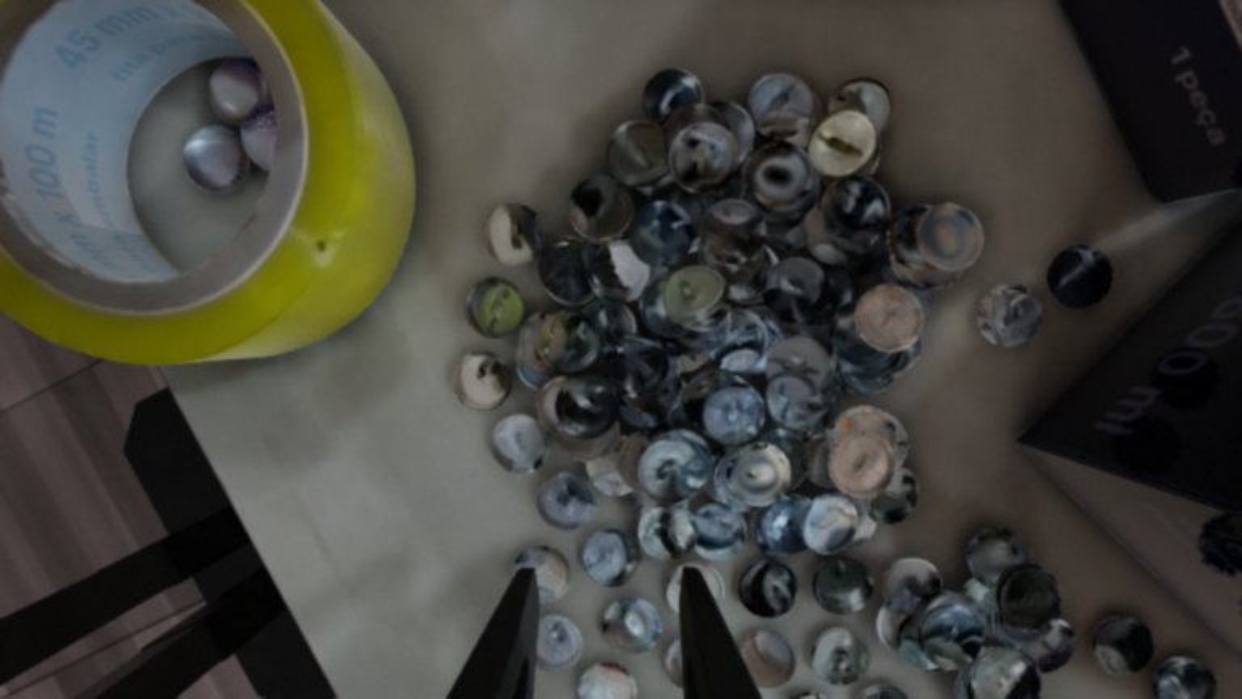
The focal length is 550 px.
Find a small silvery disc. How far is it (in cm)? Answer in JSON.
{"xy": [223, 157], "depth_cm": 17.9}
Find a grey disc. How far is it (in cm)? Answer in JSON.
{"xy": [789, 169], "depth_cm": 16.7}
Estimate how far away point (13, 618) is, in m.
0.435
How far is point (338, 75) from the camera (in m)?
0.140
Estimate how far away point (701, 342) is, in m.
0.170
